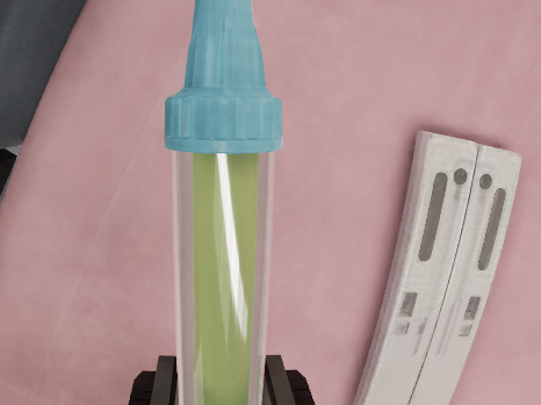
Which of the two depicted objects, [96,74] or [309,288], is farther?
[309,288]

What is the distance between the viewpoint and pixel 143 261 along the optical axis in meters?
0.224

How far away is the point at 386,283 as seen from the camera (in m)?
0.245

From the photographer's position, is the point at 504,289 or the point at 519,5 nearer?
the point at 519,5

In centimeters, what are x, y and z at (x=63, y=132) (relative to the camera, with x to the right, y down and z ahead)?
(-9.8, -3.5, 20.3)

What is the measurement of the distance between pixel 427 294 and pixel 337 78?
119 millimetres

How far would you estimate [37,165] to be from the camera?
0.672ft

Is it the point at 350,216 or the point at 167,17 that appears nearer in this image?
the point at 167,17

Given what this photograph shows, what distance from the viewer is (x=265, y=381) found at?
0.127 metres

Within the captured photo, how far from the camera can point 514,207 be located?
0.247 meters

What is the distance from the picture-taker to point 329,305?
0.800 feet

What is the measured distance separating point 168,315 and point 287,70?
0.138m

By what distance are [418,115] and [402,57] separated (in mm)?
30

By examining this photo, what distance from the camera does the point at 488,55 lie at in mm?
224

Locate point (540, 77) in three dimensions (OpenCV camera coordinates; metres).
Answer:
(0.157, -0.074, 0.232)

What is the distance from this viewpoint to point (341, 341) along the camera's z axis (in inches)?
9.88

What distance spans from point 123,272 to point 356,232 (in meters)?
0.121
